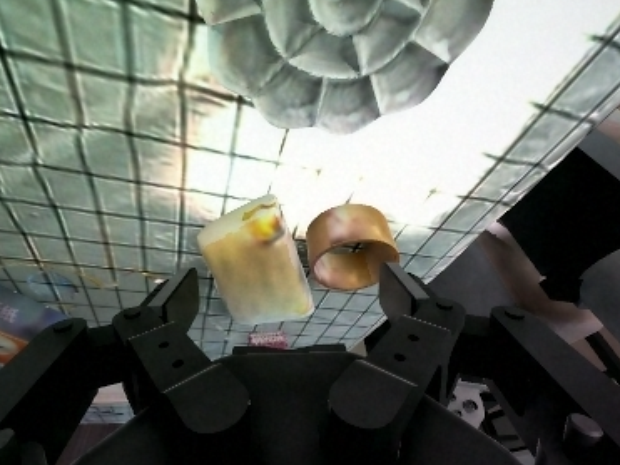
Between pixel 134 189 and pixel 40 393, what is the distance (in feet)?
0.76

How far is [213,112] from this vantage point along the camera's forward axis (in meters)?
0.22

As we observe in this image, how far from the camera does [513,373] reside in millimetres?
100

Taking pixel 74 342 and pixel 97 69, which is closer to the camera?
pixel 74 342

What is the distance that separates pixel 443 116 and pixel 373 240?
115 millimetres

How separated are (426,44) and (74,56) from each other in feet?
0.74

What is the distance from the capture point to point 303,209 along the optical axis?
0.31 m

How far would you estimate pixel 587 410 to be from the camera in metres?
0.07

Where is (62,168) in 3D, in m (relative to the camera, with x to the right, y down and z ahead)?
(-0.210, -0.055, 0.241)

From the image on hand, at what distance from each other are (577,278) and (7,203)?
0.64m

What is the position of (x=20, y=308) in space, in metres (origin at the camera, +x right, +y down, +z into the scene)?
(-0.363, 0.093, 0.367)

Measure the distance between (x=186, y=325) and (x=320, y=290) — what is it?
31.0 cm

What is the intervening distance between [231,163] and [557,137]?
0.907ft

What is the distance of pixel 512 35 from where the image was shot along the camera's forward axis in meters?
0.20

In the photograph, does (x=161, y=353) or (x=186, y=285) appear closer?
(x=161, y=353)

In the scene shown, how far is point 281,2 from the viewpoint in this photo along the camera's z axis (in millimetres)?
171

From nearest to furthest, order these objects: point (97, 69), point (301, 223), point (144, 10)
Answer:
point (144, 10)
point (97, 69)
point (301, 223)

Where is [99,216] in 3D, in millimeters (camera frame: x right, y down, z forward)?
(-208, -17, 287)

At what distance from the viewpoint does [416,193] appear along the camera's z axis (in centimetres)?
30.6

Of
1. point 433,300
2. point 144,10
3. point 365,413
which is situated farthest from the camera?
point 144,10

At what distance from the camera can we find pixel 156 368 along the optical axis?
0.07m

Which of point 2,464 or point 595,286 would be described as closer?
point 2,464

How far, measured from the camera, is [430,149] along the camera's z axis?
0.879 feet
